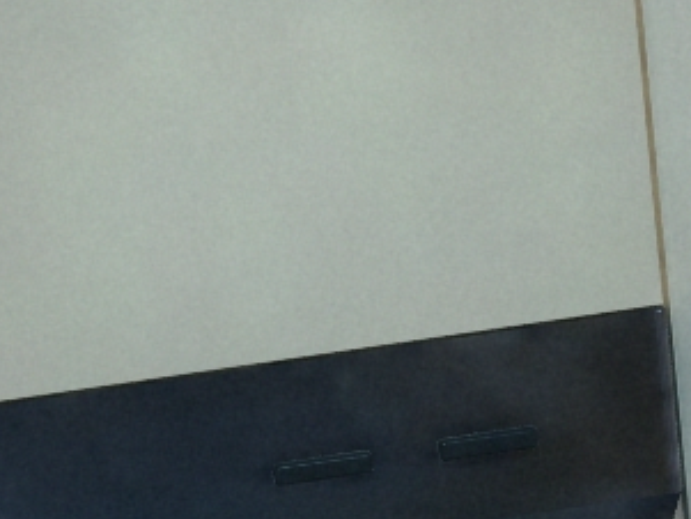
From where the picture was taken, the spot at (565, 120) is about 8 feet away.
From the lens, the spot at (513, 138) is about 8 feet away.
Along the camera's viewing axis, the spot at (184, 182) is 8 feet out.
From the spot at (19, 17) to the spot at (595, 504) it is 1 foot.
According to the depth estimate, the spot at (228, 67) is 8 feet from the camera.
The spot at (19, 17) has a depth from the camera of 8 feet.
